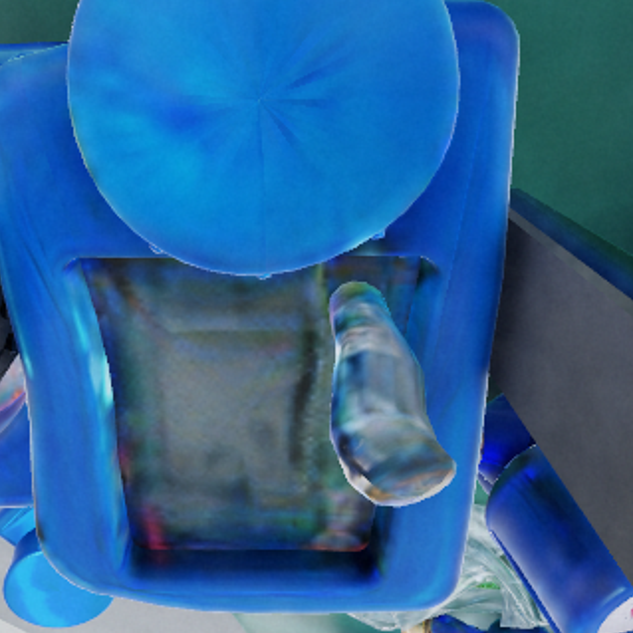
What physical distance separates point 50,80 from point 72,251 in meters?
0.022

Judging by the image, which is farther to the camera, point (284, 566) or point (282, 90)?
point (284, 566)

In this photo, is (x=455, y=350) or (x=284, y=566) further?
(x=284, y=566)

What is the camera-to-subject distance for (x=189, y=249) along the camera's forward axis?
0.060 m

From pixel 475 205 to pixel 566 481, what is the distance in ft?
0.107

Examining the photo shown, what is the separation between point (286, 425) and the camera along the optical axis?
97 mm

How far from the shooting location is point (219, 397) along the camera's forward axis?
3.69 inches

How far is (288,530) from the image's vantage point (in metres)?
0.107

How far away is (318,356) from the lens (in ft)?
0.299

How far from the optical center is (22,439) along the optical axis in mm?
104

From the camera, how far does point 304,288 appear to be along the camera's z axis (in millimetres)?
85

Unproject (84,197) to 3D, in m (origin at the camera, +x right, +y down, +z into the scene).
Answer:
(-0.030, -0.015, 0.068)

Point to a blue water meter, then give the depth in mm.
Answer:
[231, 368], 91 mm

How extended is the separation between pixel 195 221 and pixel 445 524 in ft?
0.218

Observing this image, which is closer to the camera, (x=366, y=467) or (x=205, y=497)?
(x=366, y=467)

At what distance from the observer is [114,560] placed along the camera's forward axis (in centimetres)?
9.9

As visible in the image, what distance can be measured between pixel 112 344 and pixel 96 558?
3.7 centimetres

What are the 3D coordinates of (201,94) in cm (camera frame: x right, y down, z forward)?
(-1.1, -2.2, 5.2)
